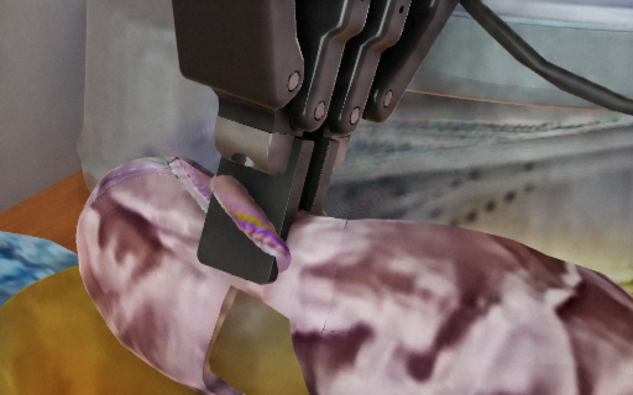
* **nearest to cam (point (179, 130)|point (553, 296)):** point (553, 296)
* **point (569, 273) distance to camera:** 354 mm
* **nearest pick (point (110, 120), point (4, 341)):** point (4, 341)
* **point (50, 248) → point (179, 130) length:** 79 mm
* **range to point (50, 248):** 596 mm
